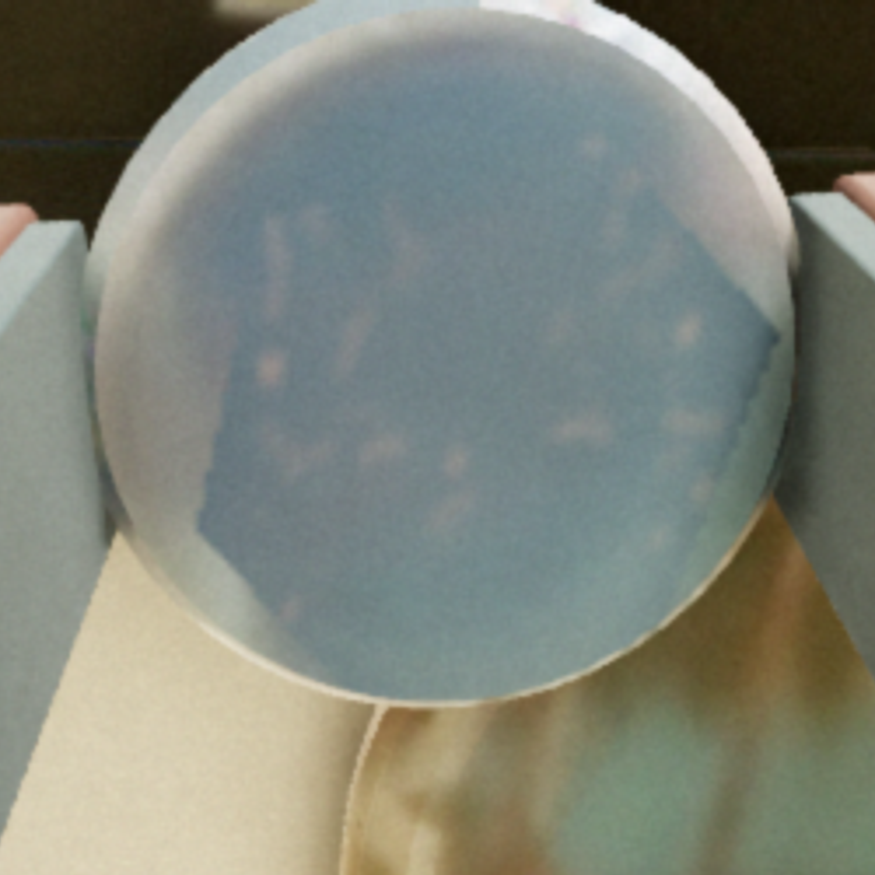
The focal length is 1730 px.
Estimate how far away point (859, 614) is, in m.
0.090
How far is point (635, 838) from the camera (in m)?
0.159
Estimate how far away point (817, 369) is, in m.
0.097
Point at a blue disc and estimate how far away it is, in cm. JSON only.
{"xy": [358, 383], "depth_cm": 10.0}
